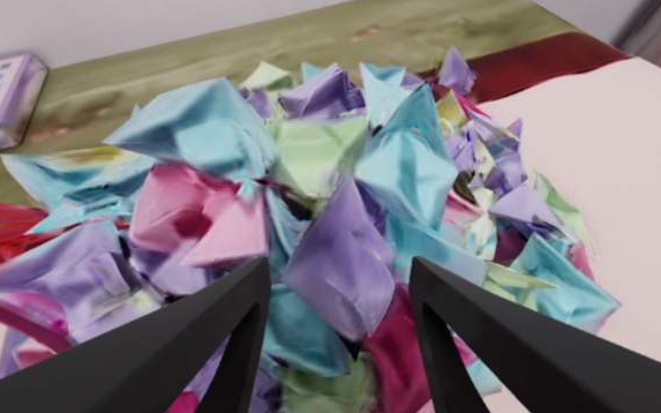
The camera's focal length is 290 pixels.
Query: In this picture, how far from the camera is the point at <97, 95>? (in centimetres)
Result: 33.4cm
Query: Tell me by how much the point at <472, 164> is farther from the camera than the point at <77, 255>. (in centimetres)
Result: 3.6cm
Query: Hey, which is nearer the camera, the point at <389, 19> or the point at <314, 316>?
Result: the point at <314, 316>
Query: Estimate the camera's range to the point at <196, 95>. (in centimetres)
Result: 10.4cm
Query: I want to know how far the point at <128, 127> is from the camera. (in centimetres)
Result: 10.1cm
Query: If I drew a straight line from the point at <97, 95> to the point at <77, 255>, how long would it be? (in centimetres)
Result: 30.1cm
